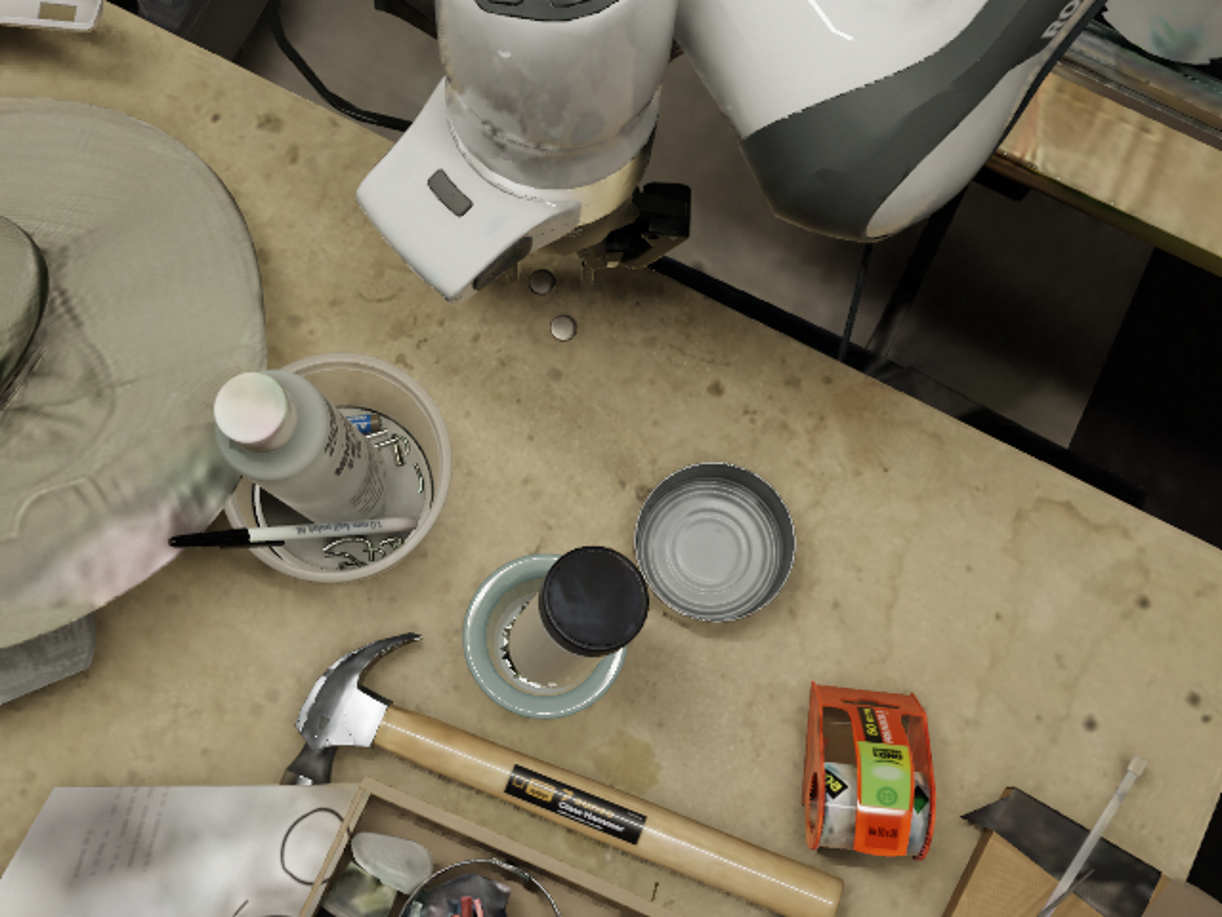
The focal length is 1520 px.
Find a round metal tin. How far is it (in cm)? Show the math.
Position in the image: (697, 520)
Edges: (677, 470), (749, 614)
Size in the image = √((749 - 677)² + (614 - 470)²) = 161 px
Real size ≈ 8.9 cm
Depth = focal length × real size / size in the image = 1520 × 8.9 / 161 = 84.0 cm
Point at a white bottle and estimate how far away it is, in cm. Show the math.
Position in the image: (344, 478)
Edges: (273, 496), (341, 414)
Size in the image = √((341 - 273)² + (496 - 414)²) = 107 px
Real size ≈ 5.1 cm
Depth = focal length × real size / size in the image = 1520 × 5.1 / 107 = 72.4 cm
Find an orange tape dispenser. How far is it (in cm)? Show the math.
Position in the image: (862, 778)
Edges: (804, 765), (933, 776)
Size in the image = √((933 - 804)² + (776 - 765)²) = 129 px
Real size ≈ 6.9 cm
Depth = focal length × real size / size in the image = 1520 × 6.9 / 129 = 81.3 cm
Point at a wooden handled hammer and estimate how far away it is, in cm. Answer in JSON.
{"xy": [548, 791], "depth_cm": 78.6}
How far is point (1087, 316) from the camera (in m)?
1.859
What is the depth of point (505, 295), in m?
0.865
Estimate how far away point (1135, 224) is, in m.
1.029
